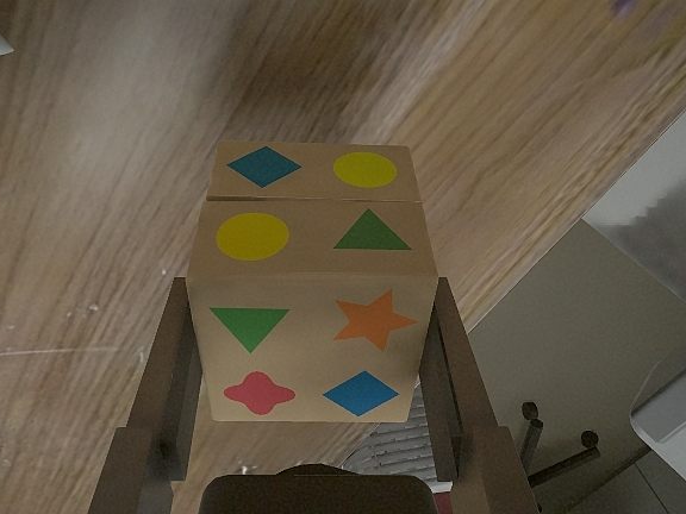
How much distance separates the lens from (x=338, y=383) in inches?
5.51

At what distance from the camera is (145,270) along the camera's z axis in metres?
0.241

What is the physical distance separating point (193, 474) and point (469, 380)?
260 millimetres

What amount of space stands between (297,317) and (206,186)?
4.48 inches

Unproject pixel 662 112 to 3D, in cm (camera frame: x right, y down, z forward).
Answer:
(12.7, -5.8, 25.2)

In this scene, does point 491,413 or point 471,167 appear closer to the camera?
point 491,413

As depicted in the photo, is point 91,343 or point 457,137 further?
point 91,343

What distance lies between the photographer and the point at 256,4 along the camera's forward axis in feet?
0.614

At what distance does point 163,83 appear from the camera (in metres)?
0.196

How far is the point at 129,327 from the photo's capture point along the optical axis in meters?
0.258

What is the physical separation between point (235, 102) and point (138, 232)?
0.064m

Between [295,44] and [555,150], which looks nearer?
[295,44]

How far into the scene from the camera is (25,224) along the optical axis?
0.706 feet

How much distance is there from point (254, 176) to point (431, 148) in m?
0.113

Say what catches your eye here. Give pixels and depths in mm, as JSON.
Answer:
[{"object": "toy cube", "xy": [318, 289], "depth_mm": 119}]

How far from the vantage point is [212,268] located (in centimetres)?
11.9

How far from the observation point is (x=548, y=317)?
68.43 inches

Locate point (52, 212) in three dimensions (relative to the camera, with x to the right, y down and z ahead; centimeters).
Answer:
(-10.5, -1.6, 21.5)
